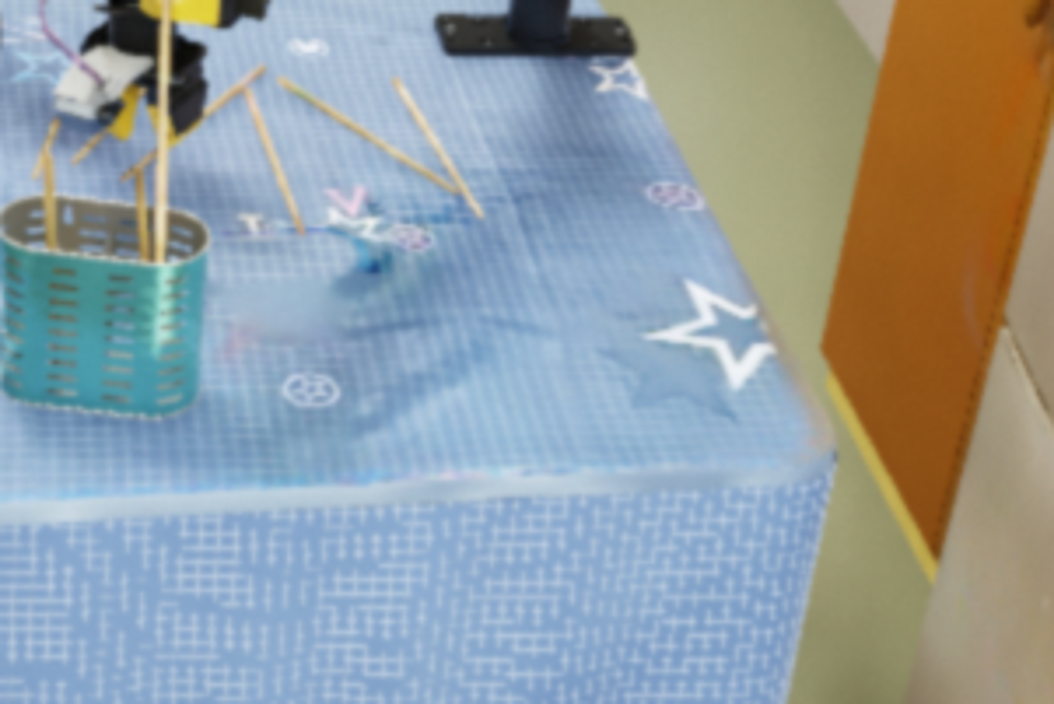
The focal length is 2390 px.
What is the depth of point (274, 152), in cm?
216.8
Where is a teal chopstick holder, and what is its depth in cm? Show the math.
Location: (141, 394)
Edge pixels: (92, 412), (103, 200)
Span in pixels = sqrt((103 - 92)^2 + (412 - 200)^2) = 212 px
True span ≈ 16.1 cm
Depth = focal length * true span / span in pixels = 2390 * 16.1 / 212 = 181.5 cm
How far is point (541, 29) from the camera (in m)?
2.401
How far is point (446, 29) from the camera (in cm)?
240.4
